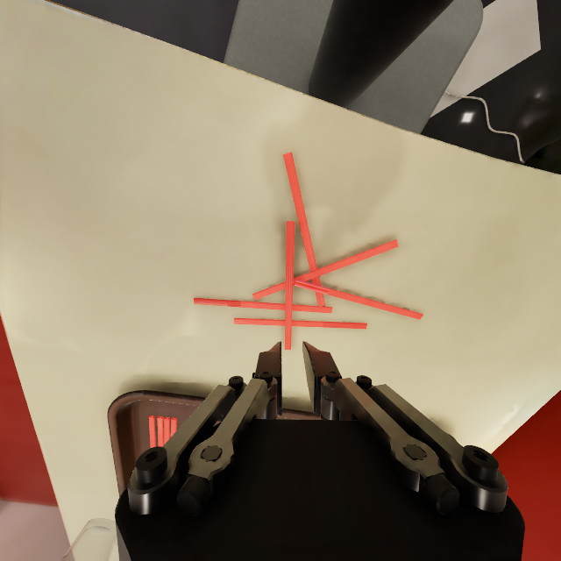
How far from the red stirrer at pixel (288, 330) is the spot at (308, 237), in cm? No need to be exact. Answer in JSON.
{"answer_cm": 9}

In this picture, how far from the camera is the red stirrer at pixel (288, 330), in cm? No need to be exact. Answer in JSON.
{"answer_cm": 22}

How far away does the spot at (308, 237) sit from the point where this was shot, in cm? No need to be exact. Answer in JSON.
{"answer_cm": 18}

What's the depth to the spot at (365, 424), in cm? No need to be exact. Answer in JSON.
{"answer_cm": 7}

